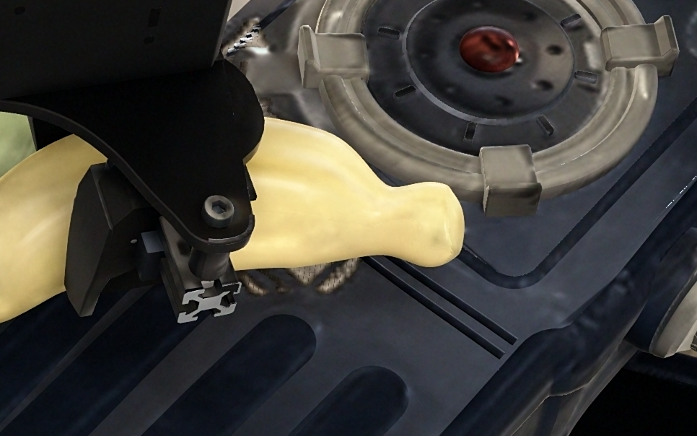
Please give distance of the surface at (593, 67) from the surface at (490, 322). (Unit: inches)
About 3.0 in
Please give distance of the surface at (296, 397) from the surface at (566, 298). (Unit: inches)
About 2.6 in
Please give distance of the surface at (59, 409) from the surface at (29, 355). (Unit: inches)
About 0.6 in
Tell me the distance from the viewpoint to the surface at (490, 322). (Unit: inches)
About 18.9 in
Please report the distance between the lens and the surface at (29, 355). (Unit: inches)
About 18.4 in
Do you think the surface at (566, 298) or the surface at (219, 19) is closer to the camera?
The surface at (219, 19)
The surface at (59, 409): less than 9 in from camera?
No
